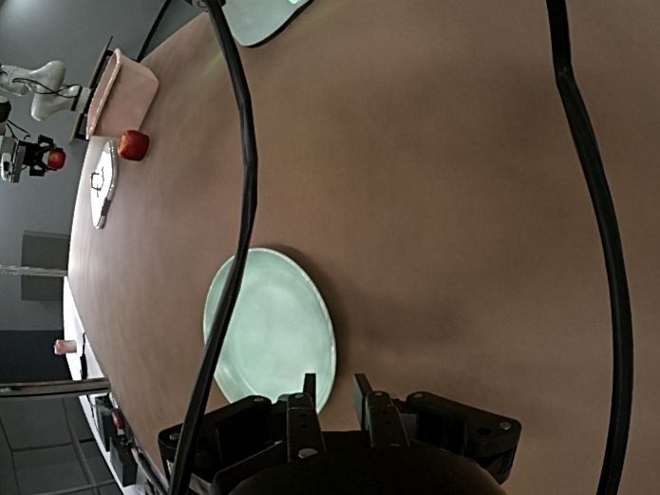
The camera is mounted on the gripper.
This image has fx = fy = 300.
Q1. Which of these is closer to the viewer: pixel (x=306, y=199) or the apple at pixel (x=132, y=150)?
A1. Pixel (x=306, y=199).

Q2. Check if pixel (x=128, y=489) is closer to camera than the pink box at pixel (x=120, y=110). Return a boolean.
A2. False

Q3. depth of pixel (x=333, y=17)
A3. 30.6 cm.

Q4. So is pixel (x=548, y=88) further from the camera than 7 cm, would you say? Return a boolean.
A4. True

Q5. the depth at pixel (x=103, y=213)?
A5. 75.5 cm.

